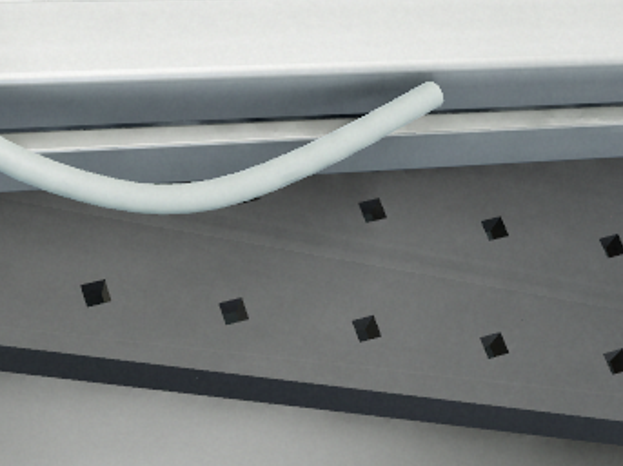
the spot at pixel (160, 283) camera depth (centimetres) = 27.3
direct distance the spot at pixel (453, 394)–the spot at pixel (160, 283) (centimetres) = 5.8
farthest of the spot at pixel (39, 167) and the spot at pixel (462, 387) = spot at pixel (462, 387)
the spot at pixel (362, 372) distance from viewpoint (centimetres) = 27.3
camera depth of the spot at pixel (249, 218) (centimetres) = 28.2
